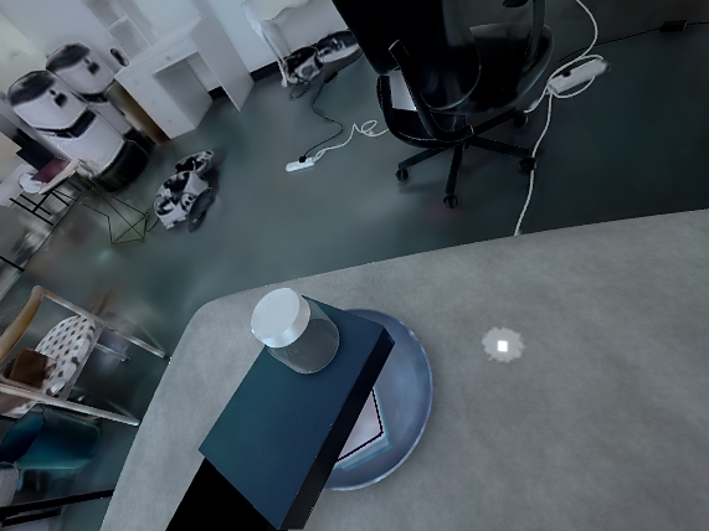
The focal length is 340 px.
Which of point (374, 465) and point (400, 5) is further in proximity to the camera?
point (400, 5)

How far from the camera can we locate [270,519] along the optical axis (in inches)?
13.55

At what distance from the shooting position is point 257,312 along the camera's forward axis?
1.273 ft

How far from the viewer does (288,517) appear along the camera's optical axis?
0.349 m

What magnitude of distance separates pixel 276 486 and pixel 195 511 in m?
0.166

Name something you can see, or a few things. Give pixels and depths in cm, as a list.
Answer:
- clear jar (323, 346): 39.8 cm
- black office chair (442, 53): 109.7 cm
- dark blue box (227, 509): 42.0 cm

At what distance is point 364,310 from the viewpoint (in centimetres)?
54.4

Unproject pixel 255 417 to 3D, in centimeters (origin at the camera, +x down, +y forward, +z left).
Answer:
(19.2, 41.9, 12.6)

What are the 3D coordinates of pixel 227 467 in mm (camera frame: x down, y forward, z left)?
(241, 394, 151)

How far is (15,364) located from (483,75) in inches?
82.43

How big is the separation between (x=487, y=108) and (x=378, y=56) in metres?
0.453

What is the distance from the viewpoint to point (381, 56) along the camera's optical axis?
126.5cm

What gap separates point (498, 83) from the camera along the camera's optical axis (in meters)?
1.251

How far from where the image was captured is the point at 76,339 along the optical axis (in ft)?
4.681

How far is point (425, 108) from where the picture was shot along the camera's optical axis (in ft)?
4.304

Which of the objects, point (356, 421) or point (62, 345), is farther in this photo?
point (62, 345)

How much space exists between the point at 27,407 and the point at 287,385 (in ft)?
5.038

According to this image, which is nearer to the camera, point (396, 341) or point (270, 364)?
point (270, 364)
